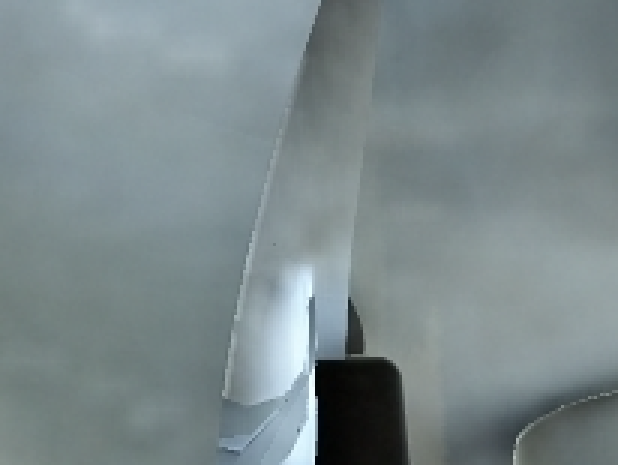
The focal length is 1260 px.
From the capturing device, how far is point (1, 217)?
5.5 centimetres

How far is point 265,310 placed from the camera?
7.8 centimetres

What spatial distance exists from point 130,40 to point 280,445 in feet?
0.11

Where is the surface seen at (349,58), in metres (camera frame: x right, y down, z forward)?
(0.002, -0.009, 0.068)

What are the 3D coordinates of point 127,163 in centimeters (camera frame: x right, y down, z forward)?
(-0.7, -0.3, 5.2)

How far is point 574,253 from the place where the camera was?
251mm

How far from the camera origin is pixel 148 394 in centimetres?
5.9

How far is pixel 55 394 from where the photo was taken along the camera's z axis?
2.40 inches

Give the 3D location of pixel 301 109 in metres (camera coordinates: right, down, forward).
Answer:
(0.000, -0.007, 0.071)

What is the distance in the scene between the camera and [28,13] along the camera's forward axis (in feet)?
0.17

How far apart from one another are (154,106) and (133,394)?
1.5cm

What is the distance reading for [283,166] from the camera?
7.4 cm

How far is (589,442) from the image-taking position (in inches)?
11.93

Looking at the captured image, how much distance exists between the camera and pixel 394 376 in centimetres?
8.9
